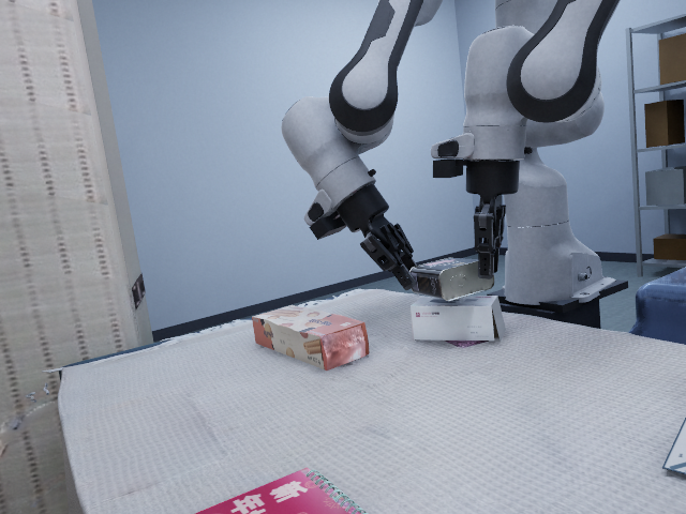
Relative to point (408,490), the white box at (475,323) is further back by 0.353 meters.
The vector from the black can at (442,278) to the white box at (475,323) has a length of 0.095 meters.
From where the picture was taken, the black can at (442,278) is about 0.793 meters away.
